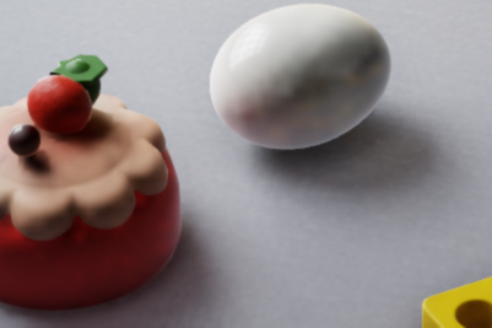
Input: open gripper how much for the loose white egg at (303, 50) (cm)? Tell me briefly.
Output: I'd put it at 5.2 centimetres.
